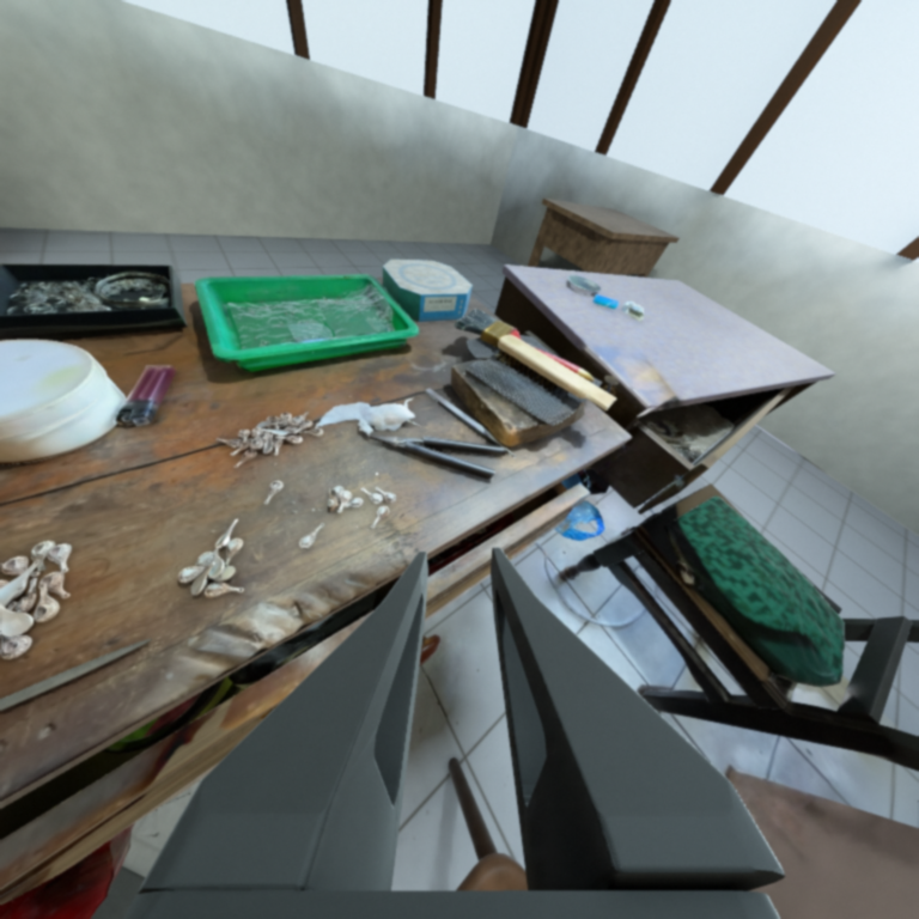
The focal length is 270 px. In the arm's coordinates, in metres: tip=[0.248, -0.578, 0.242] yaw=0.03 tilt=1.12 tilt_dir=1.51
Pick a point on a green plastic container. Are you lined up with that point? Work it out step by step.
Green plastic container: pixel (218, 328)
Spot straight below the gripper: (421, 616)
Gap right in the image: about -0.255 m
Gap up in the image: about 0.262 m
Image right, in the arm's axes = (cos(yaw), sin(yaw)) = (cos(0.03), sin(0.03)) = (1.000, 0.030)
Image up, in the arm's axes = (-sin(yaw), cos(yaw)) = (-0.030, 1.000)
Move = gap right * image right + gap up * image up = -0.255 * (1.000, 0.030) + 0.262 * (-0.030, 1.000) = (-0.263, 0.254) m
Target = tip + move = (0.248, -0.578) + (-0.263, 0.254) = (-0.015, -0.324) m
Length of the move = sqrt((-0.263)^2 + 0.254^2) = 0.366 m
Lined up (within 0.02 m)? 0.366 >= 0.02, so no
